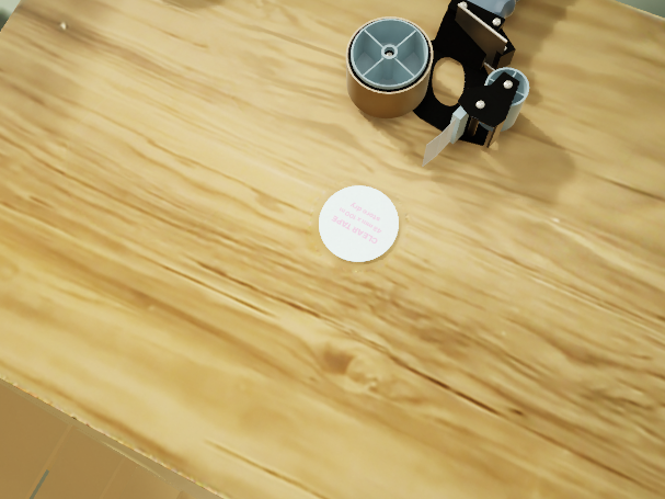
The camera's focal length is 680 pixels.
Let me know whether the tape core at 392,106 is farther from the camera than 910 mm. Return a boolean. False
What's the distance to the point at 525,94 from the camera position? 624 mm
In the actual world, the point at 72,468 is how far from the tape core at 392,106? 903 mm
So how far is the point at 389,219 from the point at 525,94? 164 mm
